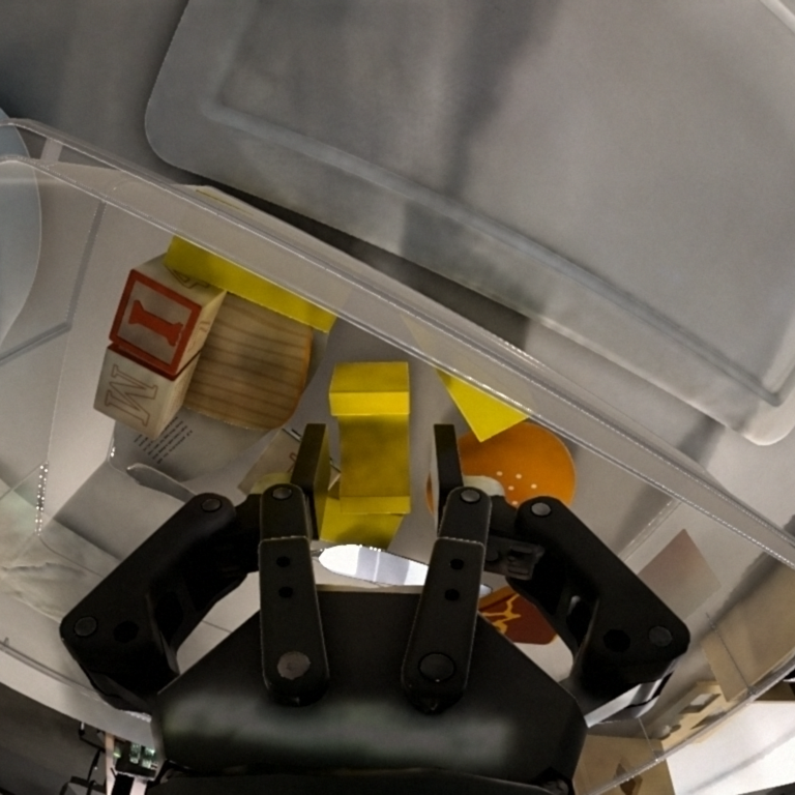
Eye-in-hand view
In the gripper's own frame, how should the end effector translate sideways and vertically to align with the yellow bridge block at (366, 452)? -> left by 0.7 cm, then down by 2.6 cm
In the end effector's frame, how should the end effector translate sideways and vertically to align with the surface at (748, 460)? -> right by 20.4 cm, then down by 4.7 cm
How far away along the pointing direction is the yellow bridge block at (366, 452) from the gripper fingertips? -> 3.4 cm
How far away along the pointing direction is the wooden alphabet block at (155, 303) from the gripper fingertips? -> 0.7 cm
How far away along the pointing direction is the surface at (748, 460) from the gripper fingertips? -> 4.9 cm
